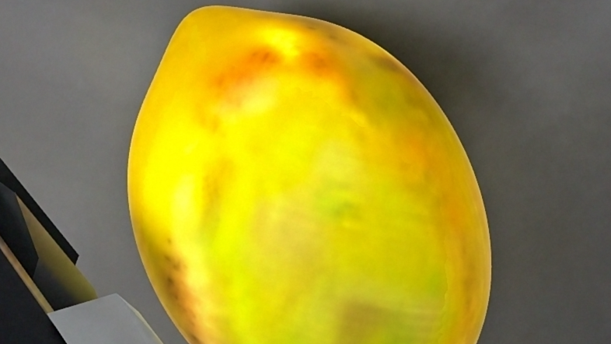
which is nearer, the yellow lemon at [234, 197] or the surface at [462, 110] The yellow lemon at [234, 197].
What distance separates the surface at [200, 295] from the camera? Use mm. Approximately 149 millimeters.
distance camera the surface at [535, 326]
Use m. Approximately 0.205 meters.
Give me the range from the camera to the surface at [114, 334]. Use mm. Approximately 37 millimeters.
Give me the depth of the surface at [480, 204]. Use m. Approximately 0.161 meters.
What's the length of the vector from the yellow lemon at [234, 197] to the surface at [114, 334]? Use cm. Approximately 10.6 centimeters.
